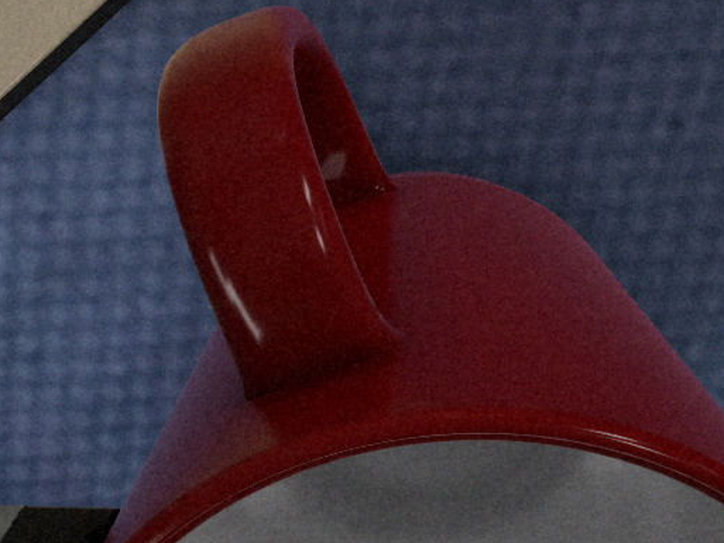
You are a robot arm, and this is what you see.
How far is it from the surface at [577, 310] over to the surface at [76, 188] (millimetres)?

106

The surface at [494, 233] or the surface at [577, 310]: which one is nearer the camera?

surface at [577, 310]

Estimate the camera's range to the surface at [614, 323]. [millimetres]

96

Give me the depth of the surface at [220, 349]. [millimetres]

107

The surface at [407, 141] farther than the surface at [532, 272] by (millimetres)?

67

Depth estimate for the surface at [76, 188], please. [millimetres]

174

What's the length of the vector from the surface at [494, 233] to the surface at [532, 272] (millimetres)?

14

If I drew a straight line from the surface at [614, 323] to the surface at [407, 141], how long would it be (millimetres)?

81

